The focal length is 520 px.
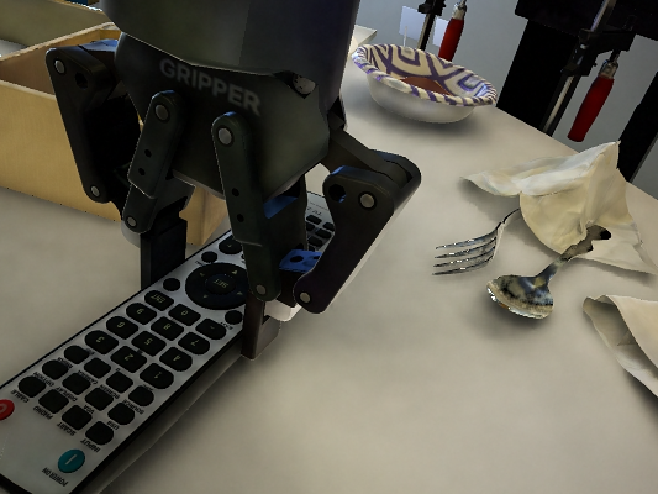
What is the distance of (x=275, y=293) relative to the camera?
19.2 centimetres

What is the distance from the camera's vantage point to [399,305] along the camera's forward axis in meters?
0.279

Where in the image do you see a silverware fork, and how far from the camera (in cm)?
(489, 256), 31.9 cm

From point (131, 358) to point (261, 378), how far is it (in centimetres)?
5.5

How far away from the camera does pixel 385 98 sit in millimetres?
495

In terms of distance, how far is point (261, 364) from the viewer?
0.230 meters

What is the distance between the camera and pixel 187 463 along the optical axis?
0.619 feet

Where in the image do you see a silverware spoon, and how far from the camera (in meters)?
(525,297), 0.303 meters

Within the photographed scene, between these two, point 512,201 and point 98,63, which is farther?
point 512,201

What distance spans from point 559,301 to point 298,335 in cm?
16.6

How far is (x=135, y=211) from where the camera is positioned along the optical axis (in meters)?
0.207

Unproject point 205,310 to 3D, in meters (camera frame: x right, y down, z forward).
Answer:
(-0.052, 0.027, 0.221)

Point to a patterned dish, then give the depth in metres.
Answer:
(473, 92), 0.542 metres

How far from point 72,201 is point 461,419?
231 mm

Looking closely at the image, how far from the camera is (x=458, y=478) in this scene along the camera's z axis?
202 mm

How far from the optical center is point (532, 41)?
651 millimetres

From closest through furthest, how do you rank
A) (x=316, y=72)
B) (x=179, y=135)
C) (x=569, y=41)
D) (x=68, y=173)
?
(x=316, y=72) → (x=179, y=135) → (x=68, y=173) → (x=569, y=41)

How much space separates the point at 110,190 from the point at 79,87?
0.041 meters

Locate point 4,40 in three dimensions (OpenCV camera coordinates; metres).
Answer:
(-0.282, -0.180, 0.467)

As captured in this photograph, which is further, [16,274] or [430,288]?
[430,288]
